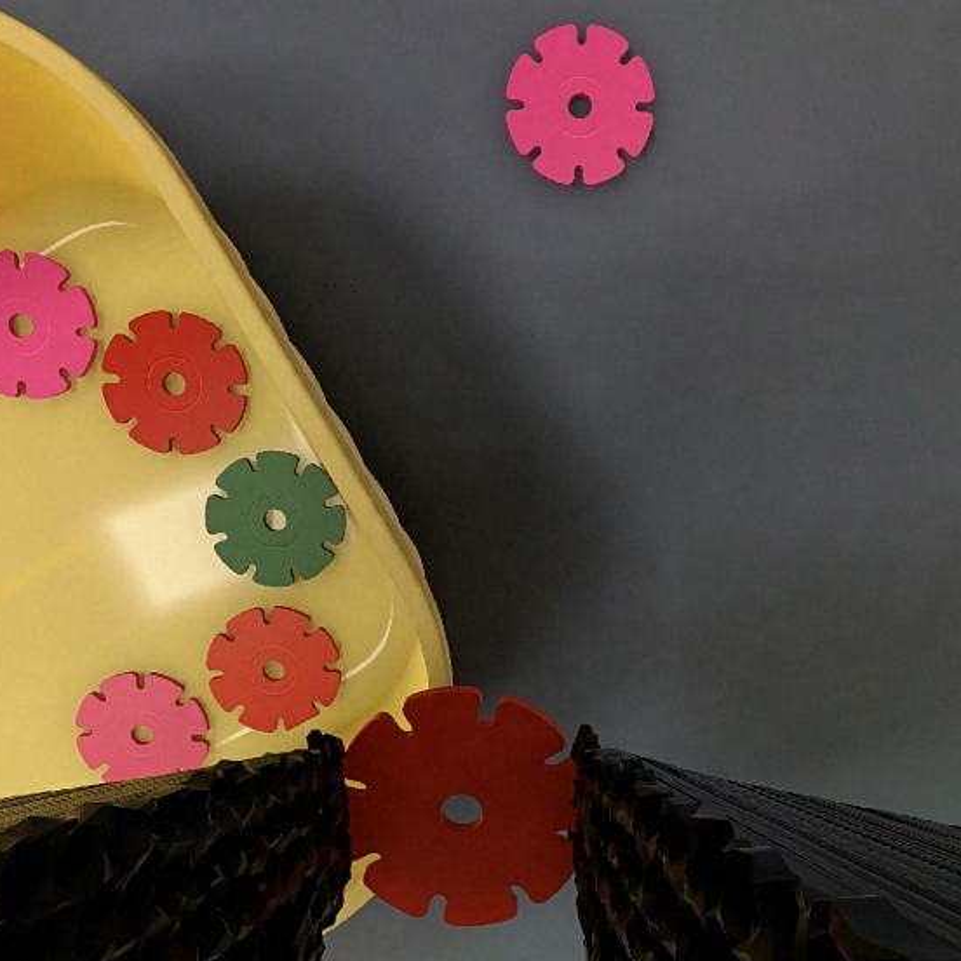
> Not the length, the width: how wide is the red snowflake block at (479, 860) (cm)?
2.9 centimeters
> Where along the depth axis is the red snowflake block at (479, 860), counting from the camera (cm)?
8.9 centimeters
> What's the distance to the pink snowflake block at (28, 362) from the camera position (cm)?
15.9 centimeters
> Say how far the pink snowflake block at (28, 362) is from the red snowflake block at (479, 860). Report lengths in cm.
15.0 centimeters
